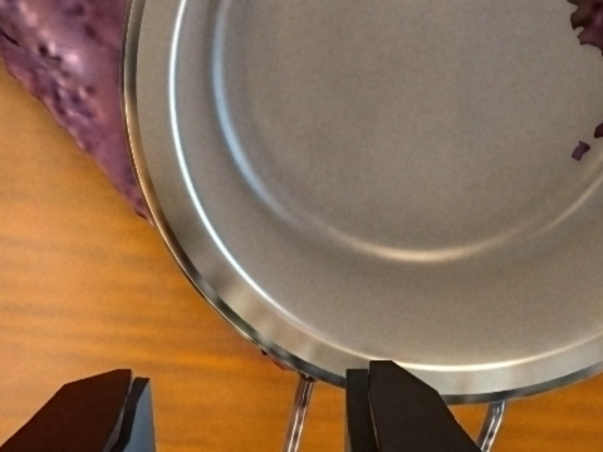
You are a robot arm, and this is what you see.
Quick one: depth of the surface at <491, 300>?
14.7 cm

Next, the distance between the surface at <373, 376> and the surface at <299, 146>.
5.7 cm

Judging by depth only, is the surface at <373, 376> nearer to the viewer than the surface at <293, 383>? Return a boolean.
true

